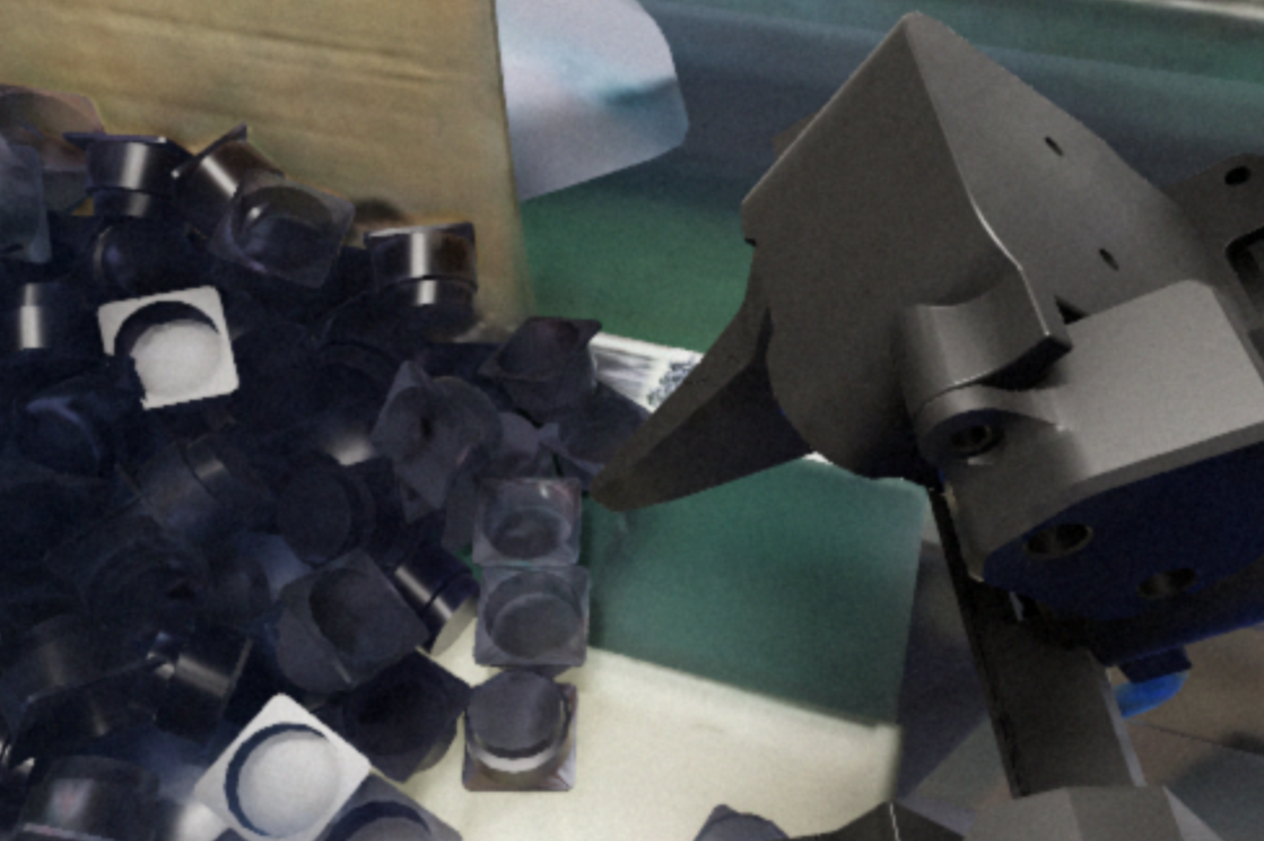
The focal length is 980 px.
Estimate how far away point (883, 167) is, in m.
0.107
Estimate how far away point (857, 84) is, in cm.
11.5
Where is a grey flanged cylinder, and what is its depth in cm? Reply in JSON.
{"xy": [260, 800], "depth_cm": 34.7}
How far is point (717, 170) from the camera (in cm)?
64.9
